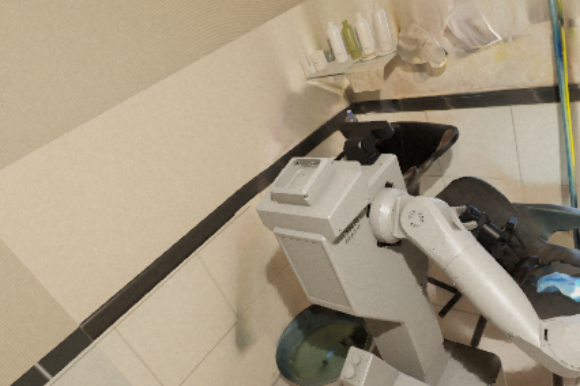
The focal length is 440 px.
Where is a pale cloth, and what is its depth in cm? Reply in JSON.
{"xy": [421, 46], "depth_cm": 193.0}
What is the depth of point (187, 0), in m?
1.74
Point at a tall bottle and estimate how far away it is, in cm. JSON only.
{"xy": [377, 18], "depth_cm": 201.1}
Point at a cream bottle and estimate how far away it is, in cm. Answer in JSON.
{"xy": [364, 33], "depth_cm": 205.1}
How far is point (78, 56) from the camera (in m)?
1.46
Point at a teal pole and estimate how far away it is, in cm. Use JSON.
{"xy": [553, 4], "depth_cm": 165.4}
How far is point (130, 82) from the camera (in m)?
1.59
